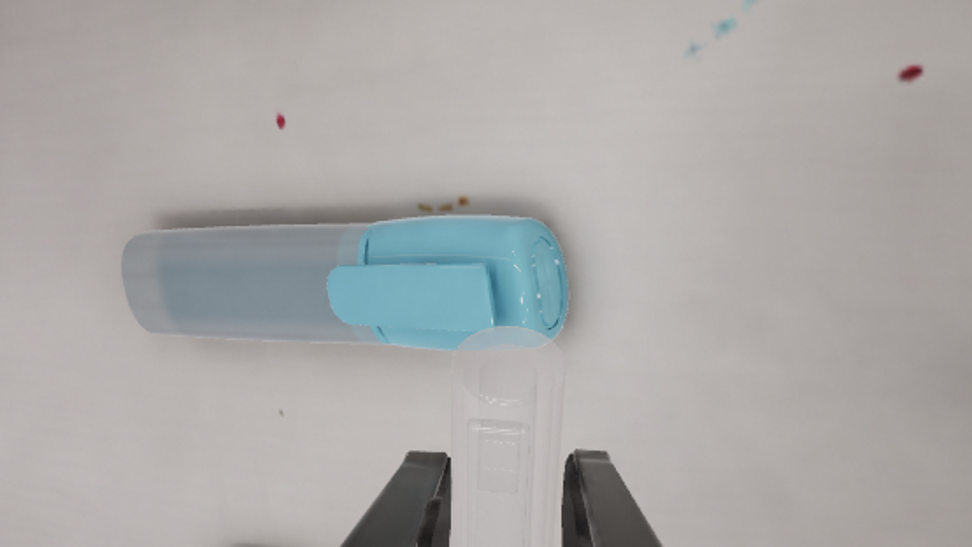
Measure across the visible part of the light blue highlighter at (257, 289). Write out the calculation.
Actual span ≈ 2.4 cm
Endpoints: (257, 226), (257, 340)
Span in the image = 340 − 226 = 114 px
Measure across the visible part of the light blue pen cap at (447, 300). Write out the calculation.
Actual span ≈ 2.6 cm
Endpoints: (447, 215), (447, 350)
Span in the image = 350 − 215 = 135 px
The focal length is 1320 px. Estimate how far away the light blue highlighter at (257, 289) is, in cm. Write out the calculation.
Distance = focal length × actual span / span in the image = 1320 × 2.4 / 114 = 27.8 cm
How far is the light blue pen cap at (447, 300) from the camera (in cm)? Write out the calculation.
Distance = focal length × actual span / span in the image = 1320 × 2.6 / 135 = 25.4 cm
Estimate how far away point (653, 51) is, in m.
0.221
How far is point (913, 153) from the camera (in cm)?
19.9
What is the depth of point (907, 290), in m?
0.205
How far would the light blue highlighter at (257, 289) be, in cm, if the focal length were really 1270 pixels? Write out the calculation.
Distance = focal length × actual span / span in the image = 1270 × 2.4 / 114 = 26.7 cm
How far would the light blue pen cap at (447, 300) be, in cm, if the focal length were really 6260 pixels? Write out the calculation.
Distance = focal length × actual span / span in the image = 6260 × 2.6 / 135 = 120.6 cm
